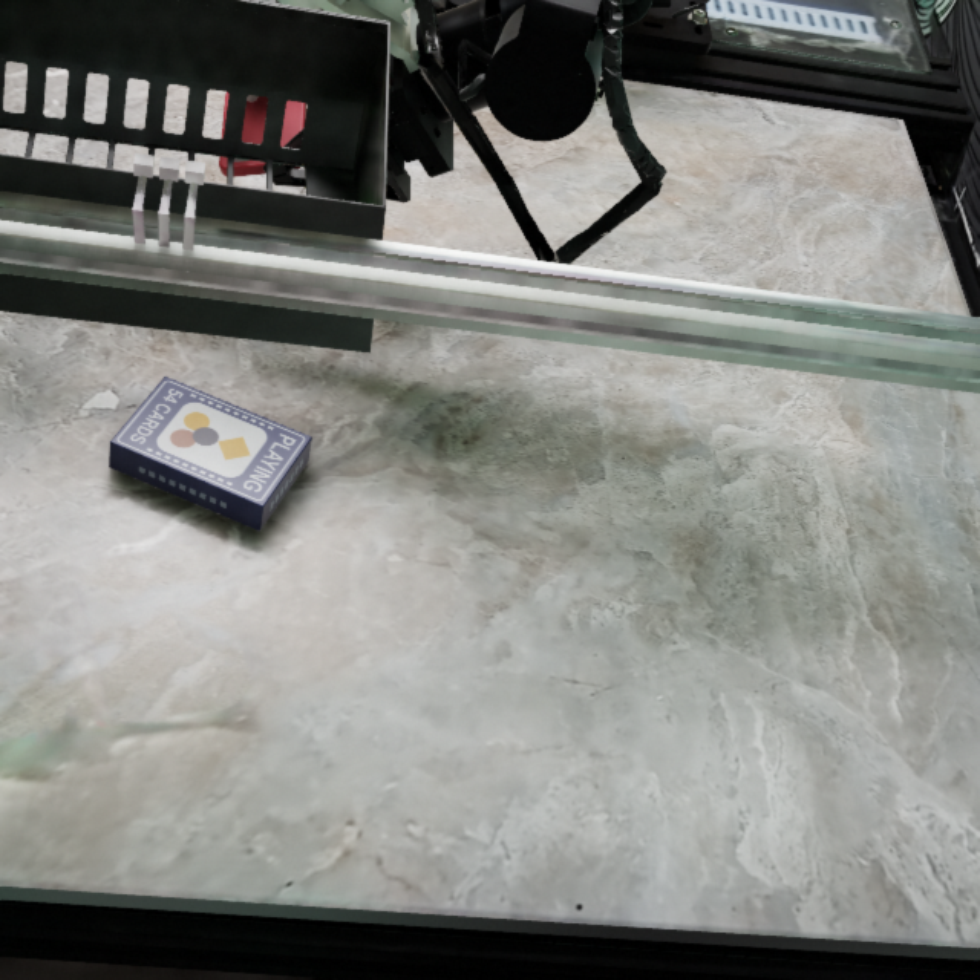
The photo places the blue card deck box seen at 195,435 at a depth of 94.2 cm.
The longest measurement of the blue card deck box seen at 195,435 is around 9.3 cm.
